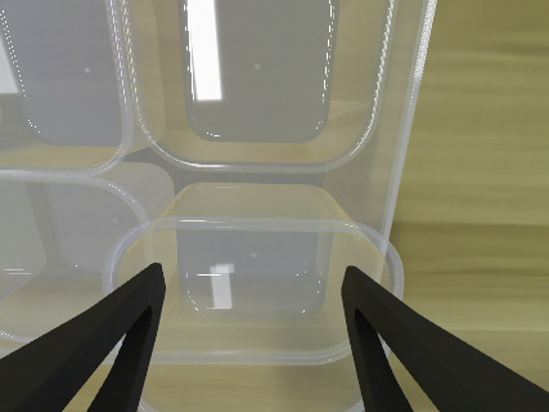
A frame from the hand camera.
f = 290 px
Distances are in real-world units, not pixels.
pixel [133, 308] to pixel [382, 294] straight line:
7 centimeters
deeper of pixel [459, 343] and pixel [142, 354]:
pixel [142, 354]
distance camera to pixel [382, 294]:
8 centimeters
